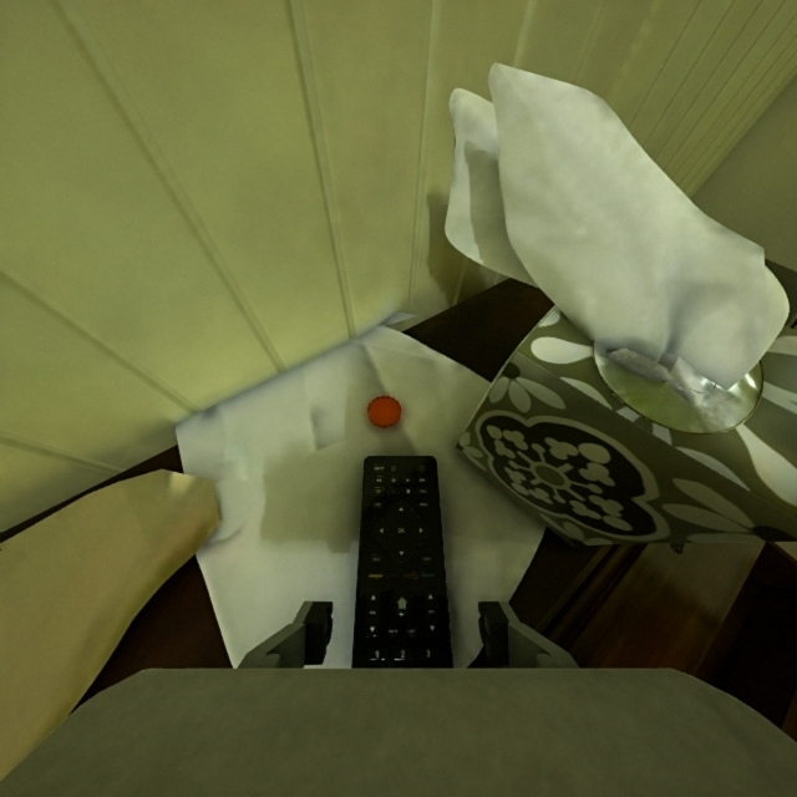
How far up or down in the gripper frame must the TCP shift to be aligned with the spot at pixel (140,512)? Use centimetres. The up/down move of the end effector in its own frame that lines it up with the spot at pixel (140,512) is 3.5 cm up.
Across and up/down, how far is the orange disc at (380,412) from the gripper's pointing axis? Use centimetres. The gripper should go 2.1 cm left and 10.9 cm up.
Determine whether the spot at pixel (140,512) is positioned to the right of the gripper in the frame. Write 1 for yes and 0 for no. 0
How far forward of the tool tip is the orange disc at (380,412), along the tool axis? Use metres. 0.093 m forward.
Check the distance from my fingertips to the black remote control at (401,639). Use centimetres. About 2.1 cm straight-line.
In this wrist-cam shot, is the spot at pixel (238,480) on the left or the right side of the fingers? Left!
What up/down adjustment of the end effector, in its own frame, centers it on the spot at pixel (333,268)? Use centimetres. The up/down move of the end effector in its own frame that lines it up with the spot at pixel (333,268) is 23.0 cm up.
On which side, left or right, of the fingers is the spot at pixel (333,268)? Left!
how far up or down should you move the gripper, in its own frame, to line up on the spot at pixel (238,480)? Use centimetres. For the arm to point straight at the spot at pixel (238,480), its up/down shift in the gripper's frame is 5.4 cm up.
